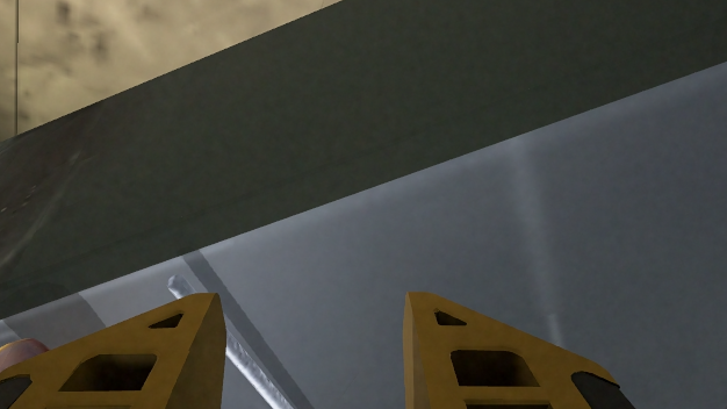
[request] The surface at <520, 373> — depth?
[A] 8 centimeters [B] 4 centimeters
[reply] [A]
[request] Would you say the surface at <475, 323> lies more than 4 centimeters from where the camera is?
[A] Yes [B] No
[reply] [A]
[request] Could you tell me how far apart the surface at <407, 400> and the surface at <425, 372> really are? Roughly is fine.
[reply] 3 centimeters
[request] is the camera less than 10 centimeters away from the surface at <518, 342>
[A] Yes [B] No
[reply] [A]
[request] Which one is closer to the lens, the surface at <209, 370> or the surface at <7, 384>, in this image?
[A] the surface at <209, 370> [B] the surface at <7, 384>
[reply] [B]
